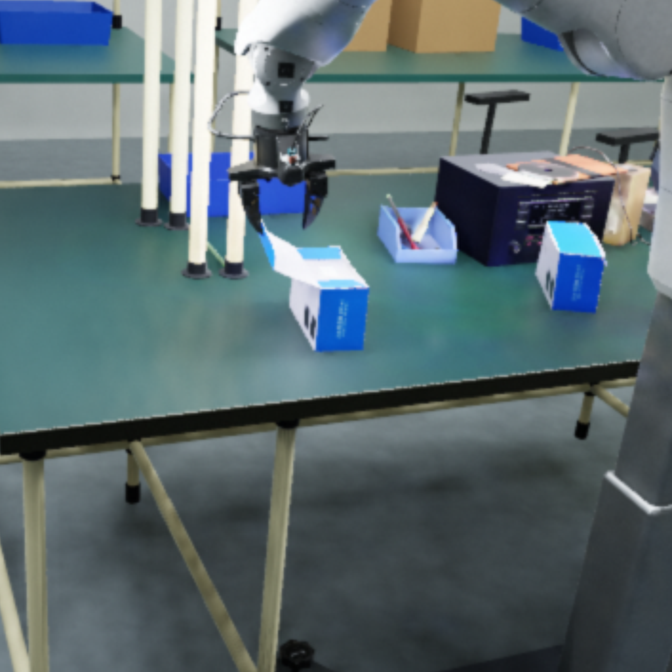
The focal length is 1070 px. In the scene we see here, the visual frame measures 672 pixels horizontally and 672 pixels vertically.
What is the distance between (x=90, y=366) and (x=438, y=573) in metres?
1.184

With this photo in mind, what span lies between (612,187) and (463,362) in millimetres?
637

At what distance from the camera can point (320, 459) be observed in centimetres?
278.5

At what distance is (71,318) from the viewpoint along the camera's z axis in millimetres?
1603

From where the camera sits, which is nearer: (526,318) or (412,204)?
(526,318)

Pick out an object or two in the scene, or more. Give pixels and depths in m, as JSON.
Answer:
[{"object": "open box", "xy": [332, 303], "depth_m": 1.552}, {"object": "blue parts bin", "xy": [429, 252], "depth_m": 1.965}]

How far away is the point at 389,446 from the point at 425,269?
40.48 inches

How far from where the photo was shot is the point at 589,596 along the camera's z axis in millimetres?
1662

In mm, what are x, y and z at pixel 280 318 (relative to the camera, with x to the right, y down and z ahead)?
(-87, -27, 1678)

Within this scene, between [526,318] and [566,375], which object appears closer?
[566,375]

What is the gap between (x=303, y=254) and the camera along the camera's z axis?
1668 mm

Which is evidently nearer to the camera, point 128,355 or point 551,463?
point 128,355

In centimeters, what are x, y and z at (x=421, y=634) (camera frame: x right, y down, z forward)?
(17.4, 60.9, 218.8)

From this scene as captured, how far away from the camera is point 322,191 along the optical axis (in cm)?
151.0

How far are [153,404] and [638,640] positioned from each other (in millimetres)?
818

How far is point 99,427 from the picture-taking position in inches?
52.23

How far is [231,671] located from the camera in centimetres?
203.1

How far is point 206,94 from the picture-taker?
1685mm
